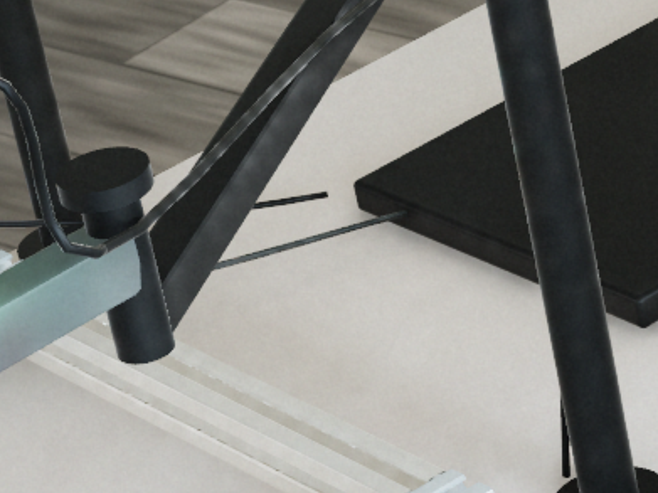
Prompt: The point at (360, 401): less than 1.2 m from camera? Yes or no?
Response: No

Prompt: Depth reading at the point at (549, 315) in meters? No need to be exact. Answer in a sentence.
Response: The image puts the point at (549, 315) at a depth of 2.2 m.

Prompt: Quick check: how far is the point at (253, 254) from the point at (61, 478) in meters? No need to be exact. Answer in a sentence.
Response: The estimated distance from the point at (61, 478) to the point at (253, 254) is 0.2 m.

Prompt: Tell me the distance between the point at (604, 450) and the point at (167, 392). [meters] No need to be exact. Answer in a sentence.
Response: The distance separating the point at (604, 450) and the point at (167, 392) is roughly 0.3 m.

Prompt: How far back from the lens is the point at (61, 478) in meters? No need to be exact. Answer in a sentence.
Response: The point at (61, 478) appears at a camera distance of 2.4 m.

